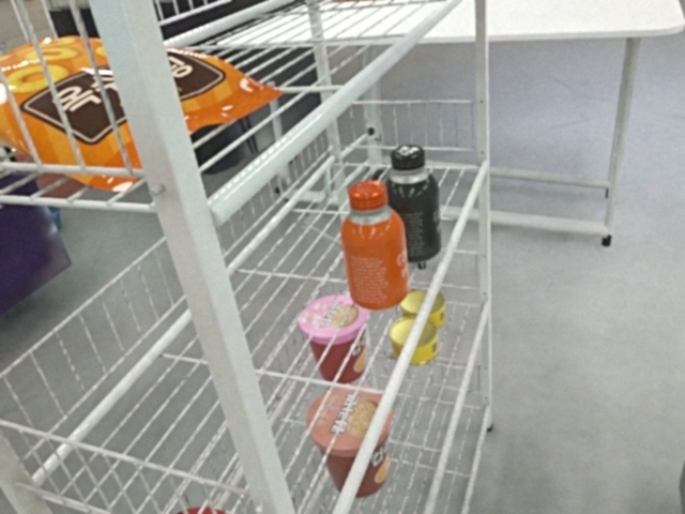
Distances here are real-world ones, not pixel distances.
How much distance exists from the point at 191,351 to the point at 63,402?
0.319 meters

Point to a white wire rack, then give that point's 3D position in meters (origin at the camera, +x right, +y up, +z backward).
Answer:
(157, 145), at (-0.067, 0.040, -0.211)

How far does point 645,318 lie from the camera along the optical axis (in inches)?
56.53

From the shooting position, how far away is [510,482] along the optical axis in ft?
3.573

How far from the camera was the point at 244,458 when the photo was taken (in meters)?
0.300

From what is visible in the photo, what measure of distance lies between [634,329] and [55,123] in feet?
4.678

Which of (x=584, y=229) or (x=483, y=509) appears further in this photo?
(x=584, y=229)

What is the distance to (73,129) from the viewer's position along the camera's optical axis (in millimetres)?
283

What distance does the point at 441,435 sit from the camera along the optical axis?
3.940 ft

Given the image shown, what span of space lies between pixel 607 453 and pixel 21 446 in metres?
1.241

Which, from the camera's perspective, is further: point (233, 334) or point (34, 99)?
point (34, 99)

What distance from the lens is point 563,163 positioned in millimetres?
2255

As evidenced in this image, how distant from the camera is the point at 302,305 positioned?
1.646m

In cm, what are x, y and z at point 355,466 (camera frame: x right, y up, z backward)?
(1.0, -15.7, -43.7)

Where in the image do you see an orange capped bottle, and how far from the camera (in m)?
(362, 244), 0.563 m

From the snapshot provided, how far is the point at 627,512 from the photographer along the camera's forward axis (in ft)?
3.322

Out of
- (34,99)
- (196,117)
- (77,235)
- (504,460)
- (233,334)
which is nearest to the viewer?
(233,334)

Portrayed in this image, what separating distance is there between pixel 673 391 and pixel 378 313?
0.706m

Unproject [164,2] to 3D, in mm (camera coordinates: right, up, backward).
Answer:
(-647, 923, -2120)
